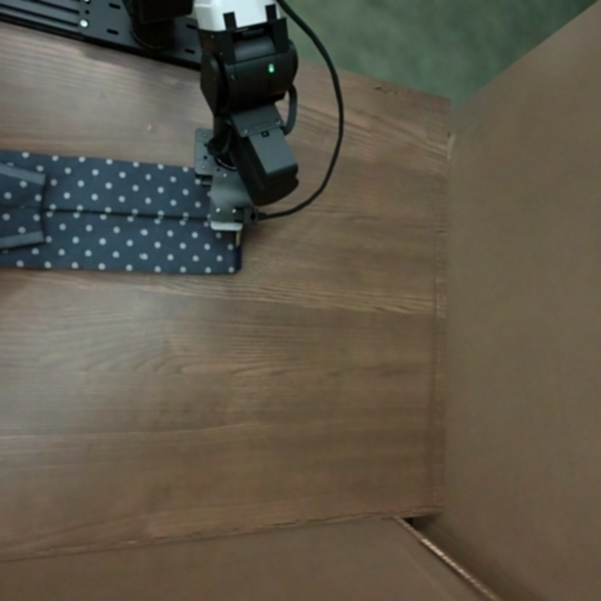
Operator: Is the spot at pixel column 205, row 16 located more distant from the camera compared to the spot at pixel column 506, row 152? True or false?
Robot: false
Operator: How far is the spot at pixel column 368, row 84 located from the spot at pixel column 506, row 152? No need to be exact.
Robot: From the spot at pixel column 368, row 84 to the spot at pixel column 506, row 152 it is 28 centimetres.
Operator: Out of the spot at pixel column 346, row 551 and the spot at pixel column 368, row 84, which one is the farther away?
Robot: Of the spot at pixel column 346, row 551 and the spot at pixel column 368, row 84, the one farther from the camera is the spot at pixel column 368, row 84.
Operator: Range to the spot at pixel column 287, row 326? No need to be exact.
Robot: The spot at pixel column 287, row 326 lies at roughly 69 centimetres from the camera.
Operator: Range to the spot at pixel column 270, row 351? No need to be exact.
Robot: The distance from the camera to the spot at pixel column 270, row 351 is 68 centimetres.
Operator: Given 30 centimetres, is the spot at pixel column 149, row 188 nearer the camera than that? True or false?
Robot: false
